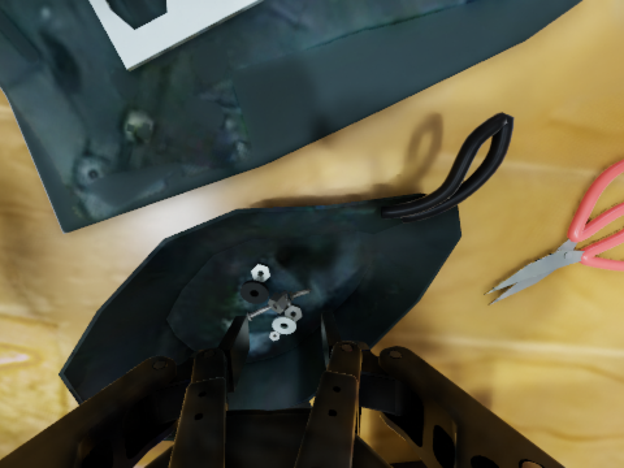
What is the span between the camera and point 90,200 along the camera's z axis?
0.176m

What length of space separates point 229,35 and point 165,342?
226 mm

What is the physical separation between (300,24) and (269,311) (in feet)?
0.674

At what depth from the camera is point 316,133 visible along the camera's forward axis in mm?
181

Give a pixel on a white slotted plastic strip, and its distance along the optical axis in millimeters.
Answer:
(160, 39), 159 millimeters

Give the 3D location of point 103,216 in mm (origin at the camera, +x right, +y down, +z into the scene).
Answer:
(-151, -12, 180)

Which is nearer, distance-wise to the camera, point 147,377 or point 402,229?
point 147,377

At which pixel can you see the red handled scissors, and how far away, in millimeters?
(519,284), 222 millimeters

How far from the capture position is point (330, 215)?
0.570 feet

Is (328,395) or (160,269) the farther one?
(160,269)

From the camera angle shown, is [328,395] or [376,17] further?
[376,17]

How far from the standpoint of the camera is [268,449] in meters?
0.067

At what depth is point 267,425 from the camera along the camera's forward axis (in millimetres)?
74

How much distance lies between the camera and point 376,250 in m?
0.207

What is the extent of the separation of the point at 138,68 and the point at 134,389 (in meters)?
0.187

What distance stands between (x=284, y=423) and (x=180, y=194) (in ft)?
0.534

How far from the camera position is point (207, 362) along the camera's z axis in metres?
0.099

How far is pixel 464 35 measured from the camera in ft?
0.581

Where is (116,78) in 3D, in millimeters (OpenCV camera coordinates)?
(-129, -102, 164)
